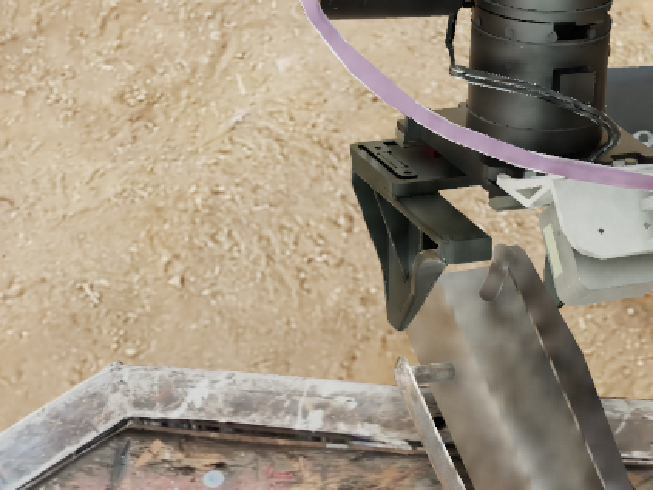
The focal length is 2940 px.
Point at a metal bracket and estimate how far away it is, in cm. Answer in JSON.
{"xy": [476, 317], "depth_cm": 128.1}
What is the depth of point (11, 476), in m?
1.28
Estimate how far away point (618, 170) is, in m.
1.09
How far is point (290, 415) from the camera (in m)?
1.29
